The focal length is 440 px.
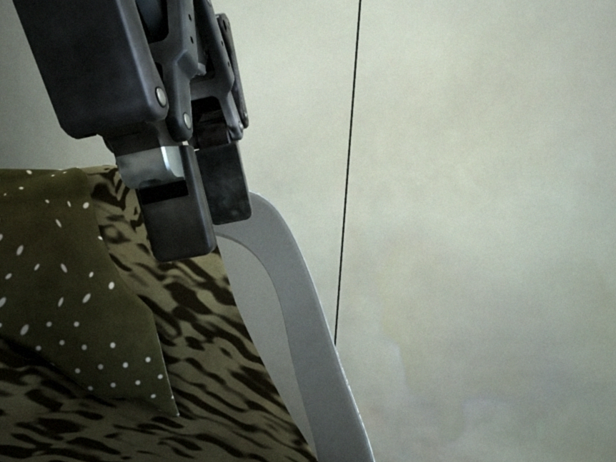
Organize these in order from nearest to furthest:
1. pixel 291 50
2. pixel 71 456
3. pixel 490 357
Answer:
pixel 71 456, pixel 490 357, pixel 291 50

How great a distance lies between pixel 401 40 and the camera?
1.14 meters

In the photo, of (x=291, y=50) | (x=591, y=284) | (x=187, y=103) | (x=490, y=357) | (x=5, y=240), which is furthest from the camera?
(x=291, y=50)

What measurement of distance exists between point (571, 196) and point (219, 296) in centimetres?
99.1

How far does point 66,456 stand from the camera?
0.28 meters

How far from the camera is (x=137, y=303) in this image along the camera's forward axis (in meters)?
0.26

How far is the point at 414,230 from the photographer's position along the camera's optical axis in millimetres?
1196

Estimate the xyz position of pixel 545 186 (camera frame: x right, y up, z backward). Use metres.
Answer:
(0.557, 0.105, -1.039)

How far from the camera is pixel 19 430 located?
257 millimetres

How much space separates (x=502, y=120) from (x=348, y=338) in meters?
0.74

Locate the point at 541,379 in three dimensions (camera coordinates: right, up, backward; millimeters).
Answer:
(585, -374, -1103)

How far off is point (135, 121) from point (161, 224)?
41 mm

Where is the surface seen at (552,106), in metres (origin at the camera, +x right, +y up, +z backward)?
(0.555, 0.283, -1.011)

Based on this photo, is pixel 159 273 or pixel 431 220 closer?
pixel 159 273

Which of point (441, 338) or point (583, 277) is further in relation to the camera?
point (441, 338)

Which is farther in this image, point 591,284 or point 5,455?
point 591,284

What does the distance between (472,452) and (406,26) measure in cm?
115.9

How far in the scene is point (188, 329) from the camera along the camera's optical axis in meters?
0.28

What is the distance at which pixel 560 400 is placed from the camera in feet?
3.57

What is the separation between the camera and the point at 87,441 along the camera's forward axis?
0.914ft

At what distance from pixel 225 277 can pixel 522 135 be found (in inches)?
38.20

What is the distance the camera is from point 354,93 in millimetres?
1217

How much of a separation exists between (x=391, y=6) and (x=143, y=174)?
3.881 feet
